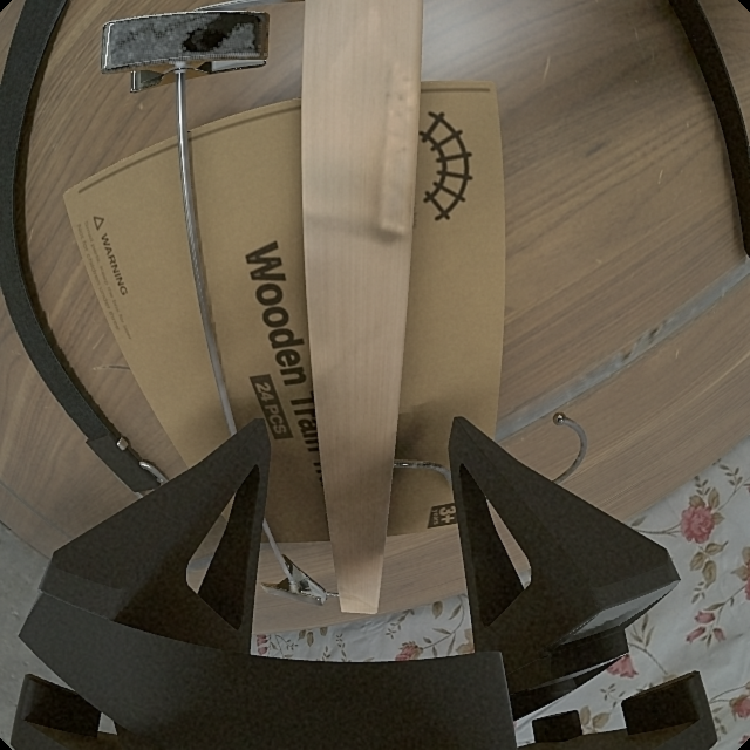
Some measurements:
1. How far does the arm still need to advance before the fingertips are even with point [619, 192]?
A) 41.1 centimetres
B) 90.2 centimetres
C) 18.7 centimetres
D) 8.5 centimetres
D)
2. Where's point [619, 192] relative to the claw, left or right?
A) right
B) left
A)
3. Sideways distance, fingertips to the belt located at [108, 449]?
A) left by 19.6 centimetres
B) right by 19.6 centimetres
A)
4. Does the ray from the fingers go within 4.5 centimetres of point [472, 183]?
A) No
B) Yes
A)
5. teleop check: sideways distance from claw to the wooden hanger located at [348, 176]?
Left by 0.1 centimetres
6. How far is point [407, 29] laterally from where the fingertips are?
Right by 1.3 centimetres
7. tcp to the belt located at [108, 449] along the approach axis, how far
A) 3.6 centimetres
B) 28.0 centimetres
C) 14.1 centimetres
D) 7.1 centimetres
D)
